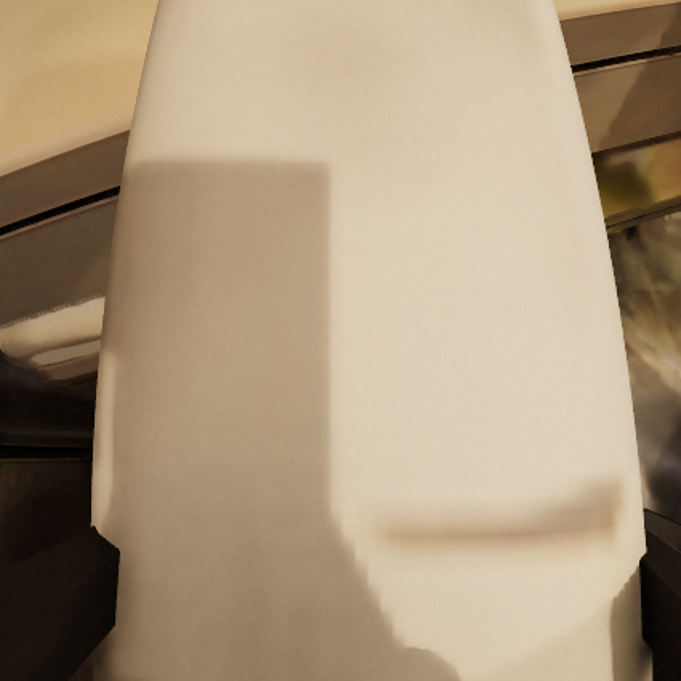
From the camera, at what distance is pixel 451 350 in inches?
2.86

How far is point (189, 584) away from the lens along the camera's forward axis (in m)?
0.070

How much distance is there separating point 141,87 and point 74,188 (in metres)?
0.234

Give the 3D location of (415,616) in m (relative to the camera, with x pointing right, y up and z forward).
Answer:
(0.008, -0.031, 0.066)

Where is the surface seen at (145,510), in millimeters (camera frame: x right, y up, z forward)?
(-24, -21, 73)

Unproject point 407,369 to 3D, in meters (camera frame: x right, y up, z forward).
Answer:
(0.008, -0.003, 0.072)

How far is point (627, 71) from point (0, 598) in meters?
0.396

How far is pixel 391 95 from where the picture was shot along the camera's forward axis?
0.265ft

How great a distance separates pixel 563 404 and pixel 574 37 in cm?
28.3

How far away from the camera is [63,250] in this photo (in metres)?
0.372

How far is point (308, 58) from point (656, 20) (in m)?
0.294

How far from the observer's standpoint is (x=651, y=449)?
1.050m

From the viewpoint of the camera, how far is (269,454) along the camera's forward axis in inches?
2.82

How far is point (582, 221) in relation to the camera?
0.081 meters

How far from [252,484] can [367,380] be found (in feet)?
0.058

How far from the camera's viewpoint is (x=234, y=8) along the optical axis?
3.48 inches

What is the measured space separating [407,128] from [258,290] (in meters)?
0.028

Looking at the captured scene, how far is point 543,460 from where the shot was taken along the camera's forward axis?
0.070 m
